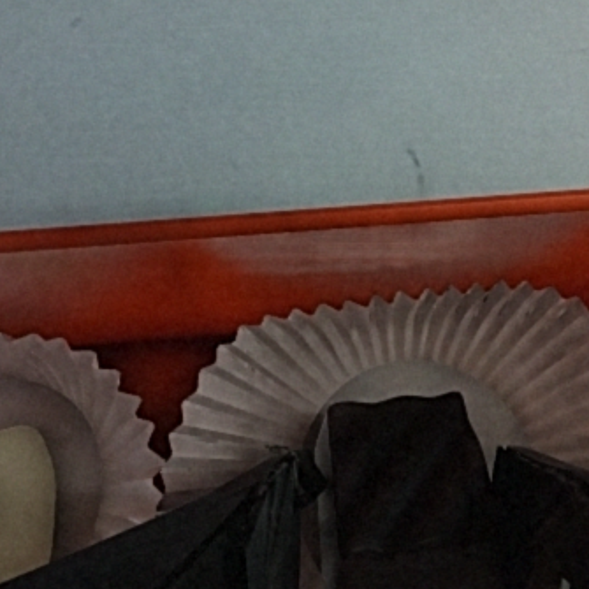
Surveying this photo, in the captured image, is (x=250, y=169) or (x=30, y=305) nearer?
(x=30, y=305)

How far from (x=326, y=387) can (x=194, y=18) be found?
11.6cm

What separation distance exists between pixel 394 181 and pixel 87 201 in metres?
0.078

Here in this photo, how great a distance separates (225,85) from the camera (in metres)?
0.127

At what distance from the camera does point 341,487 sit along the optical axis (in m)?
0.063

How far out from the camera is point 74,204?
0.122 meters

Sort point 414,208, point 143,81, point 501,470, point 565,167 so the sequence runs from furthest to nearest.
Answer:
point 143,81 > point 565,167 > point 501,470 > point 414,208

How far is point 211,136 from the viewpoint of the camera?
123 mm

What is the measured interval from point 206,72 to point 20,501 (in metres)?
0.109

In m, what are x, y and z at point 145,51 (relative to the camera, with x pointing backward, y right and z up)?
(-0.135, -0.042, 0.071)

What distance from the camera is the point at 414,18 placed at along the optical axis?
12.6 cm

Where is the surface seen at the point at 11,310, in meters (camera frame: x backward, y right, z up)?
(-0.081, -0.045, -0.002)

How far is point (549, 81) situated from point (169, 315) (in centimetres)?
11.5

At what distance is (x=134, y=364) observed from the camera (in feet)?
0.344

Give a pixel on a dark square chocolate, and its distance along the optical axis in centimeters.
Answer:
(412, 523), 5.9 centimeters

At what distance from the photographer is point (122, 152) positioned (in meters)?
0.125

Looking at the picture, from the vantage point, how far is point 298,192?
11.4 cm

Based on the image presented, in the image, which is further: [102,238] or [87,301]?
[87,301]
